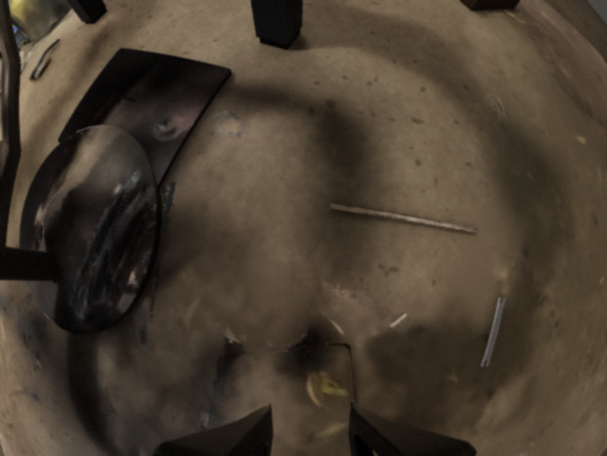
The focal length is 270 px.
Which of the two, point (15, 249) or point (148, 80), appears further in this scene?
point (148, 80)

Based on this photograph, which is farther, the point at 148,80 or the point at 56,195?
the point at 148,80

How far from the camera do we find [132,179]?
0.28m

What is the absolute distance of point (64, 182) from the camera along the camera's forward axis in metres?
0.27

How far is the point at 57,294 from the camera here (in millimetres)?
249

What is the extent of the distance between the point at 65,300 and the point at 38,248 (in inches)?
3.87

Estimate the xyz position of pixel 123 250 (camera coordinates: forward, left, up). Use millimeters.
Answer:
(263, 207, -26)

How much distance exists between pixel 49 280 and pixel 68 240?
73 mm

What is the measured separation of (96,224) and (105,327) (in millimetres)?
128

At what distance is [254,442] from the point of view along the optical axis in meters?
0.07

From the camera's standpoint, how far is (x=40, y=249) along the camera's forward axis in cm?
25.6

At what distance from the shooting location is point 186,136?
30.1 cm

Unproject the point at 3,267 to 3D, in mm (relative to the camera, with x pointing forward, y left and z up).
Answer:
(158, 326, -43)

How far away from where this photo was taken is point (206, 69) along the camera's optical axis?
0.32m

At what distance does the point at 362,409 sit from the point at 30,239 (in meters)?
0.47

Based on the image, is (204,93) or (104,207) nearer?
(104,207)

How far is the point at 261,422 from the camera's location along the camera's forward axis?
0.274 ft
